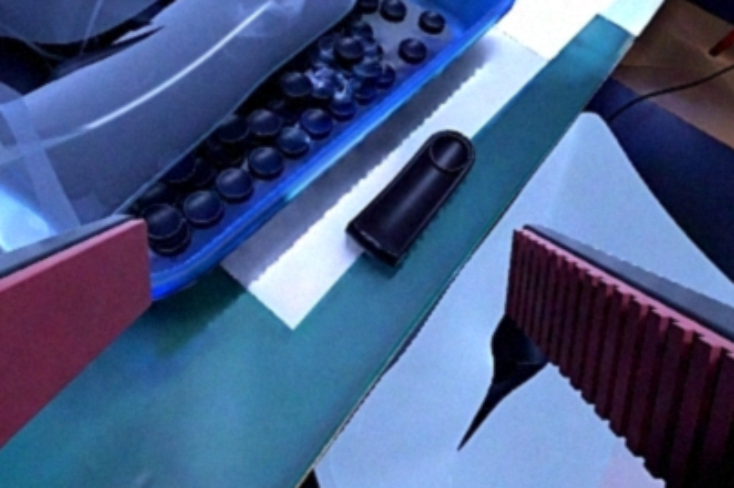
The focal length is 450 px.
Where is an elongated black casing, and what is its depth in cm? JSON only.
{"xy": [439, 162], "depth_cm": 21.9}
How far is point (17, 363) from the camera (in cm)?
6.4
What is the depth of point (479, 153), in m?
0.240
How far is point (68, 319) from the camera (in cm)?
7.6
